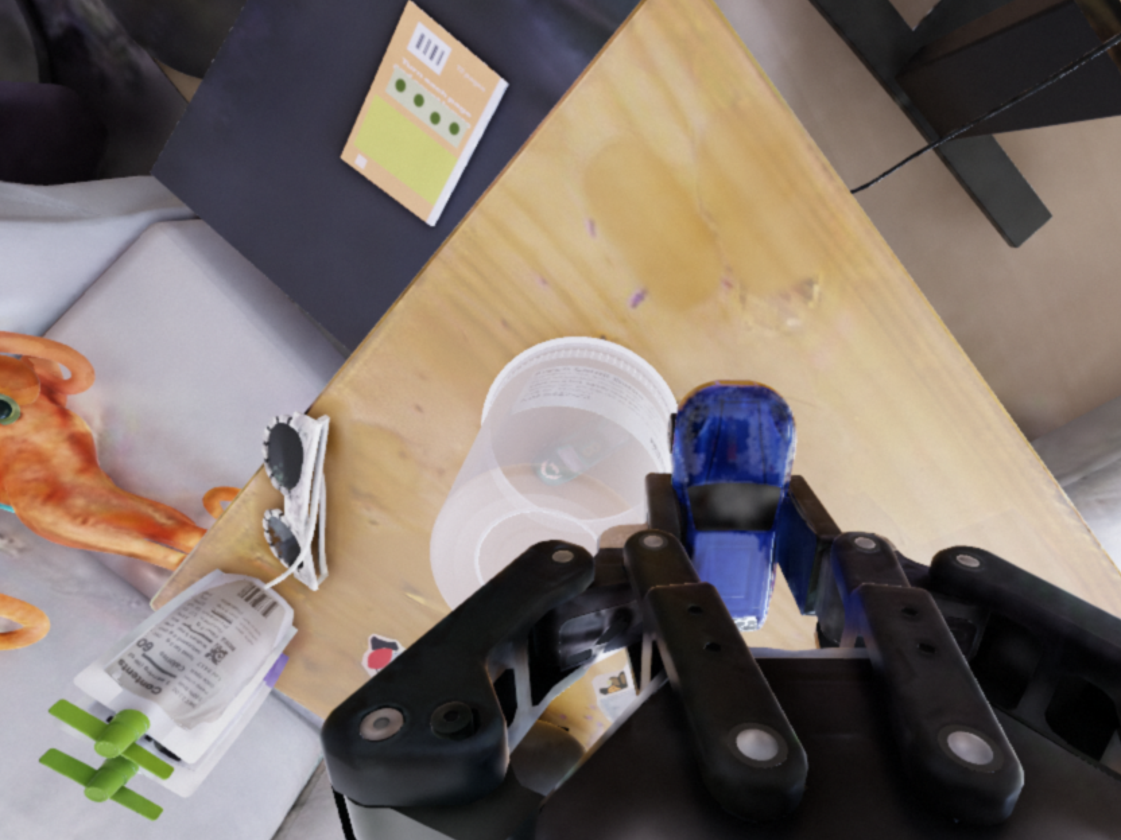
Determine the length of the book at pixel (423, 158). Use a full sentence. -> The object referred to as the book at pixel (423, 158) is roughly 193 millimetres long.
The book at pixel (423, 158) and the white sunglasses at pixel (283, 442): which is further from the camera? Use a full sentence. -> For the book at pixel (423, 158) versus the white sunglasses at pixel (283, 442), the deeper object is the book.
